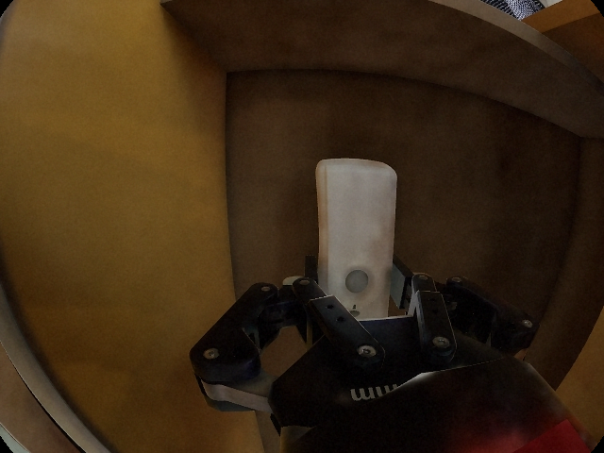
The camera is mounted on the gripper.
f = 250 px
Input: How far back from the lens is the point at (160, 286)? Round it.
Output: 0.09 m
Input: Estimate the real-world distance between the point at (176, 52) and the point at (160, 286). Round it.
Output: 0.11 m
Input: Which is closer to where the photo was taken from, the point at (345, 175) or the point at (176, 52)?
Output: the point at (176, 52)
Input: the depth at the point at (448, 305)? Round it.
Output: 0.11 m
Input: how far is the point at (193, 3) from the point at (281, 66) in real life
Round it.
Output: 0.10 m
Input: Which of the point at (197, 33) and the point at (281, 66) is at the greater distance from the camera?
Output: the point at (281, 66)
